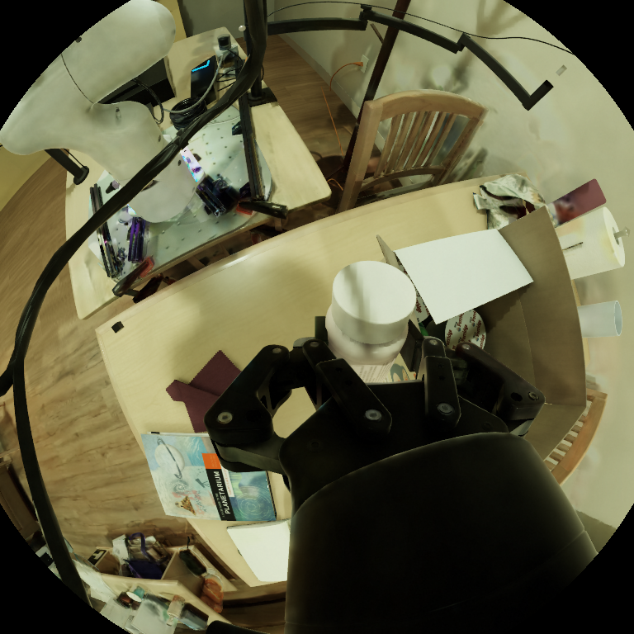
**What distance separates the surface at <128, 280> from the camera, in m?**
0.416 metres

**which is deeper the purple strip near <579, 203> or the surface at <67, 379>**
the surface at <67, 379>

**between the surface at <405, 381> and the surface at <309, 149> which is further from camera**
the surface at <309, 149>

**What depth does the camera see the surface at <384, 357> at, in m?**
0.134 metres

**does the camera sit more than 0.2 metres from the surface at <188, 173>
Write 1 for yes and 0 for no.**
1

